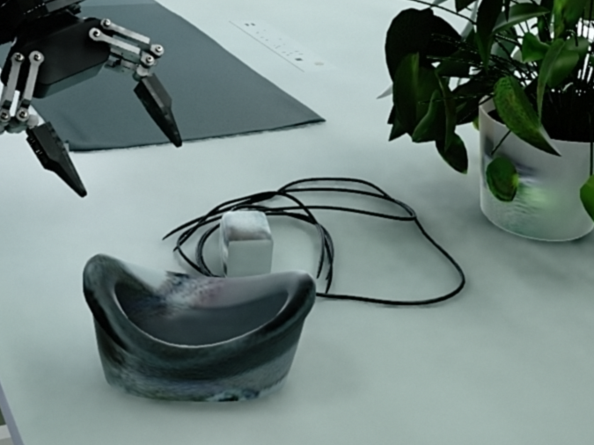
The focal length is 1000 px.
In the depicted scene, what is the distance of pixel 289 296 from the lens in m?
0.747

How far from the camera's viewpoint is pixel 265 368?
2.437 feet

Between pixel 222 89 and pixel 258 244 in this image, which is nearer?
pixel 258 244

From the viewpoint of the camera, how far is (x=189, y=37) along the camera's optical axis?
5.259ft

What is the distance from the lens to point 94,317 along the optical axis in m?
0.722

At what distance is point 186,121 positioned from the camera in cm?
126.4

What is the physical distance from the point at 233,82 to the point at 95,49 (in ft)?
2.150

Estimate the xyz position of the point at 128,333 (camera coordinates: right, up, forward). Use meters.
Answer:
(-0.120, -0.079, 0.716)

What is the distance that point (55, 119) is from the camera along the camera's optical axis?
48.73 inches

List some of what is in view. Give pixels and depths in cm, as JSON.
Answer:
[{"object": "green potted plant", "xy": [575, 166], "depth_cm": 98.3}, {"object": "charger", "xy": [238, 229], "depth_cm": 90.9}]

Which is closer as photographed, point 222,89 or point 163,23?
point 222,89

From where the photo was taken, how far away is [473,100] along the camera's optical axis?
1.097 meters

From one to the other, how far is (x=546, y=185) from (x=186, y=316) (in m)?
0.406

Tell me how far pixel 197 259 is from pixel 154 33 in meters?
0.778

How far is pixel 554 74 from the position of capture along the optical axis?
3.010ft

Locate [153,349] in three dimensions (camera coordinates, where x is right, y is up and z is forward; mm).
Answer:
(-102, -90, 715)

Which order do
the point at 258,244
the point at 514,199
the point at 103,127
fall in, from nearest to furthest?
the point at 258,244
the point at 514,199
the point at 103,127

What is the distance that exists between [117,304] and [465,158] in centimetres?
48.2
